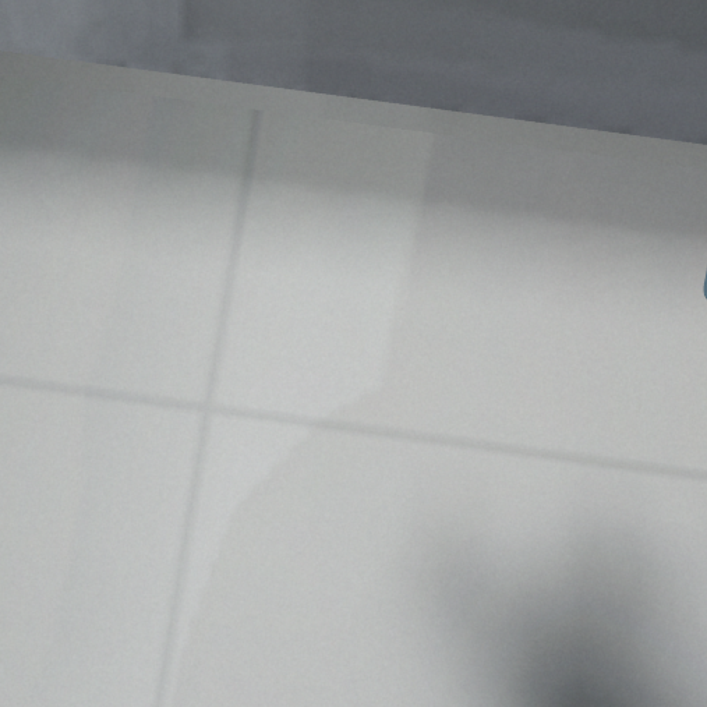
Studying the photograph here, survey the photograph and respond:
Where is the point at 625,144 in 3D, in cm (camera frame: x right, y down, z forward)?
(15.7, -12.1, 61.3)

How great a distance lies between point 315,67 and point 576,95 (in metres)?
0.15

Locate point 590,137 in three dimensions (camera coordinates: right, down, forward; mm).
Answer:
(137, -125, 610)

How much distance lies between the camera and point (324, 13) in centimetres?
60.9

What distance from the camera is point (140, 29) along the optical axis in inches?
23.58

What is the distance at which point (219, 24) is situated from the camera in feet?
1.98

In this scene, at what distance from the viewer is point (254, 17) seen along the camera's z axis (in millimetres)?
606

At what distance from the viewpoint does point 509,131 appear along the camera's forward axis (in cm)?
61.5

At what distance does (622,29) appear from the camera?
619 mm

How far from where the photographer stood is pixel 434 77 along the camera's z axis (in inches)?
23.75

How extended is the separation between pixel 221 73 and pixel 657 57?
0.25m

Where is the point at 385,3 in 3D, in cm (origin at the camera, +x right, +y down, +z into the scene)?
(1.9, -20.5, 61.4)

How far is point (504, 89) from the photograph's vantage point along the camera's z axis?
0.60m

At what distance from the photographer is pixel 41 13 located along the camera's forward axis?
598 mm
